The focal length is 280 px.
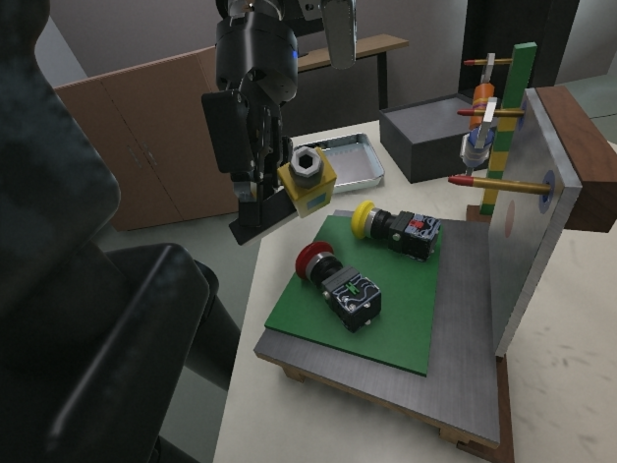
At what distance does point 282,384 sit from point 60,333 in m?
0.206

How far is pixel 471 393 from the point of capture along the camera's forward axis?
174 millimetres

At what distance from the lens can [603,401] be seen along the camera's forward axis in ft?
0.682

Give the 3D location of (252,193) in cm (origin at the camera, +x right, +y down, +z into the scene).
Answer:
(-4.8, -3.2, 23.2)

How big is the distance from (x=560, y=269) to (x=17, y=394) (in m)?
0.539

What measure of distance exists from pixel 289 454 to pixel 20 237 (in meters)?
0.260

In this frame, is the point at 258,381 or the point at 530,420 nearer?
the point at 530,420

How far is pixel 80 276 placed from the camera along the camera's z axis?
256 mm

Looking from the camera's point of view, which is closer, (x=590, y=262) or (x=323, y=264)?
(x=323, y=264)

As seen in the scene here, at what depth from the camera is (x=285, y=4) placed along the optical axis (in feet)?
0.840

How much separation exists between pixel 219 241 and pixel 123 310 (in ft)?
4.832

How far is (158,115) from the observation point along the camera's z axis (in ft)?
4.877

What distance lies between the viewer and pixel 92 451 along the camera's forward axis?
0.225 m

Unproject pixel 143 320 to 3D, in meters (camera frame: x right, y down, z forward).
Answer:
(-0.180, 0.097, 0.301)

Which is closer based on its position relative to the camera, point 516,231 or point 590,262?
point 516,231

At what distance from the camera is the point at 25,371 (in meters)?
0.254

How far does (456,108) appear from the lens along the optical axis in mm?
546
